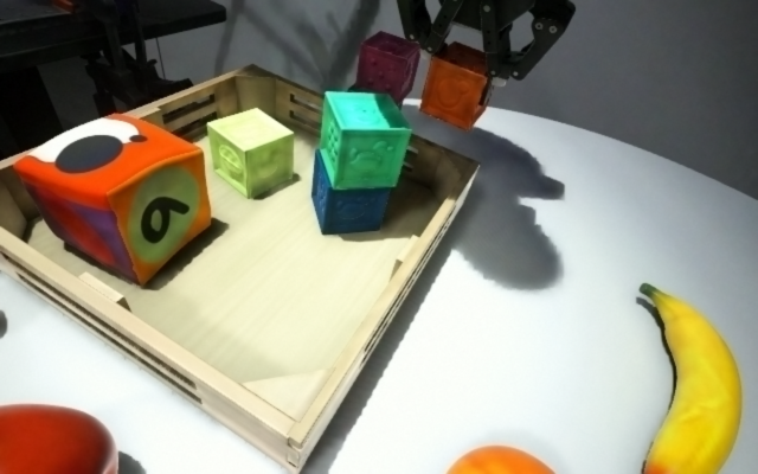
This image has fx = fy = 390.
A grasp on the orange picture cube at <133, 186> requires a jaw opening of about 107 mm.
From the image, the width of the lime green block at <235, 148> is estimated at 81 mm.
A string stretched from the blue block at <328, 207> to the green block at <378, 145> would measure 68 mm.
